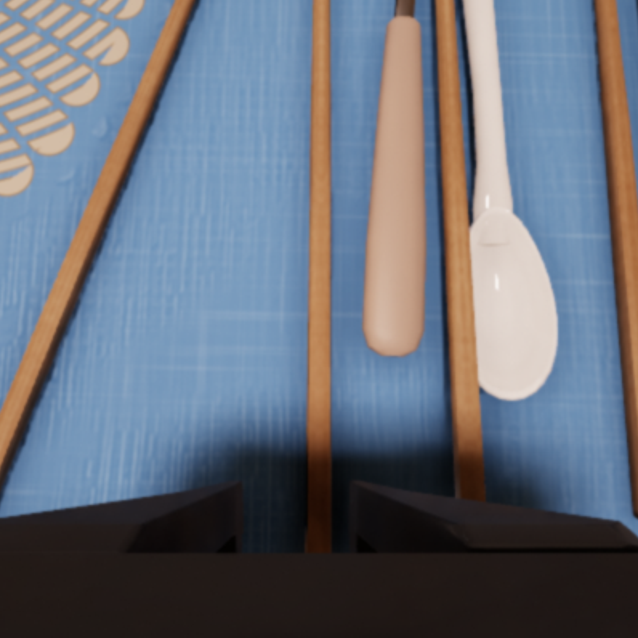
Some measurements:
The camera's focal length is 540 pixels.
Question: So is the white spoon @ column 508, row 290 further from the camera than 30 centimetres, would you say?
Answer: No

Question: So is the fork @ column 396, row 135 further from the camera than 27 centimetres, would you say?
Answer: No

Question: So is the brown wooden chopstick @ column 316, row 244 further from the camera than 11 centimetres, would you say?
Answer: Yes

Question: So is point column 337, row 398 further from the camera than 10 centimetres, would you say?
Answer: Yes

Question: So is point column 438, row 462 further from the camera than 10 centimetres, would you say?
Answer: Yes

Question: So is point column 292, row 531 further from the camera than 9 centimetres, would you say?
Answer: Yes

